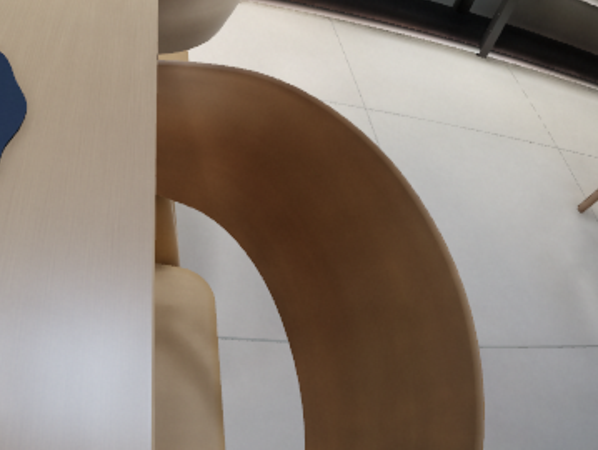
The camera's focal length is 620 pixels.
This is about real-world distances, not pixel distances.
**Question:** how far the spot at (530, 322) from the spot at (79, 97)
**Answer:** 138.5 centimetres.

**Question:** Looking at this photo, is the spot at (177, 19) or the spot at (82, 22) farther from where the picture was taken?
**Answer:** The spot at (177, 19).

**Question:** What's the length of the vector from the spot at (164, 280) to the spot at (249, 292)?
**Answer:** 60.3 centimetres.

